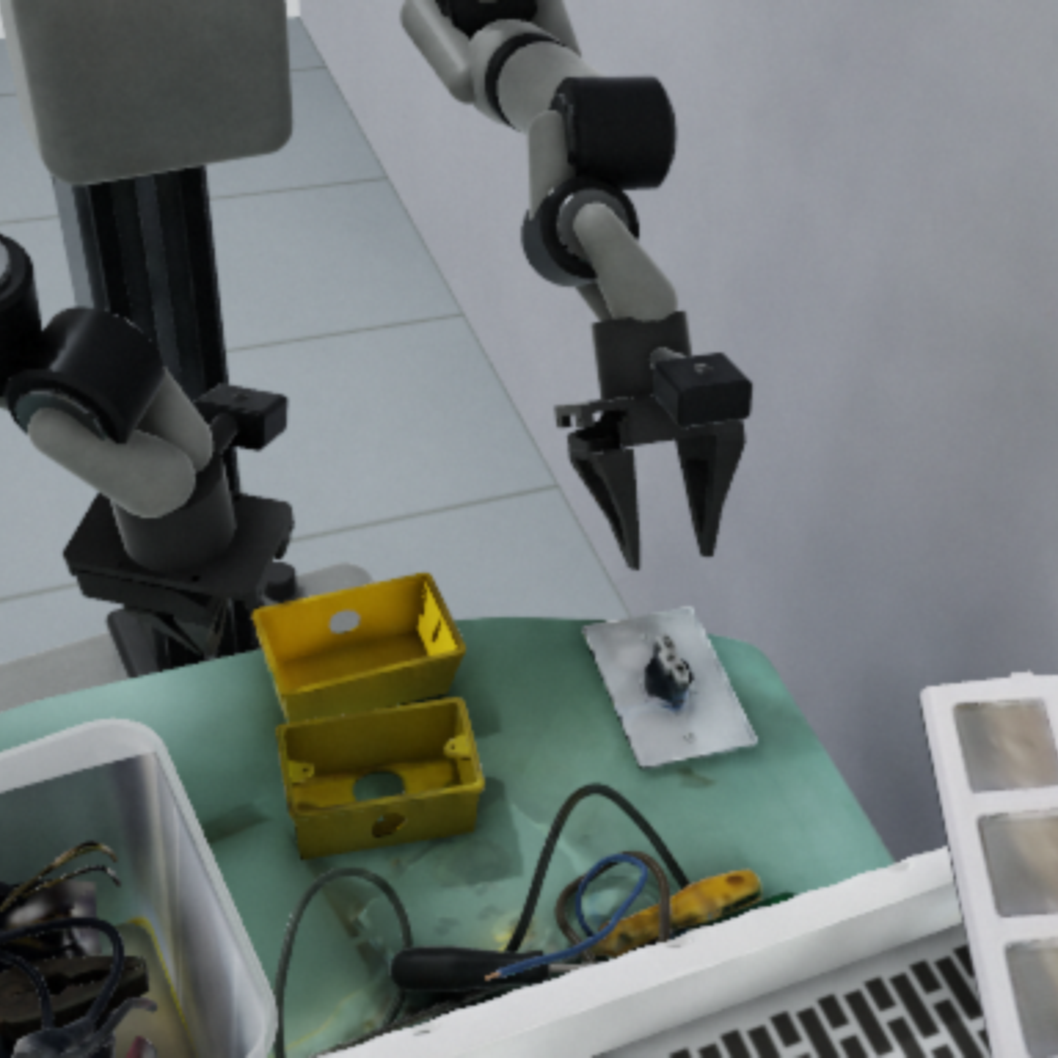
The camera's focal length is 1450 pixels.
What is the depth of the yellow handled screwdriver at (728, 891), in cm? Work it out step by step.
Real span ≈ 5.4 cm
Opposite edges: (669, 911), (760, 881)
Span in the image = √((760 − 669)² + (911 − 881)²) = 96 px
Distance = focal length × real span ÷ span in the image = 1450 × 5.4 ÷ 96 = 81.6 cm
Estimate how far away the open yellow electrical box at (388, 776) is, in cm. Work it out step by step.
Real span ≈ 10.6 cm
Opposite edges: (284, 793), (478, 762)
Span in the image = √((478 − 284)² + (793 − 762)²) = 196 px
Distance = focal length × real span ÷ span in the image = 1450 × 10.6 ÷ 196 = 78.4 cm
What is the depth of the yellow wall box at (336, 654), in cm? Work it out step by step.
Real span ≈ 11.2 cm
Opposite edges: (270, 669), (456, 628)
Span in the image = √((456 − 270)² + (669 − 628)²) = 190 px
Distance = focal length × real span ÷ span in the image = 1450 × 11.2 ÷ 190 = 85.5 cm
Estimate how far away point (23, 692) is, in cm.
155.0
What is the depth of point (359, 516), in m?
2.088
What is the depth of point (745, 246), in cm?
147.7
